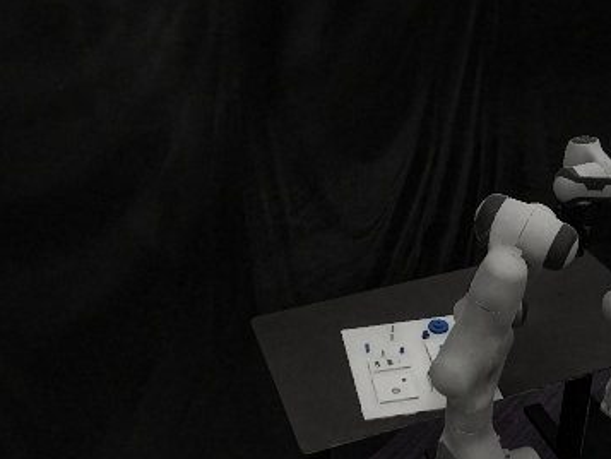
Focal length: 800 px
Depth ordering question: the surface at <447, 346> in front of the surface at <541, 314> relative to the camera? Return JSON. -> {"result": true}
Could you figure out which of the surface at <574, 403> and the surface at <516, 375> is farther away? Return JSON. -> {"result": "surface at <574, 403>"}
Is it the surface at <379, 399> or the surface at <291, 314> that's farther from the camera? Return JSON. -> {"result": "surface at <291, 314>"}
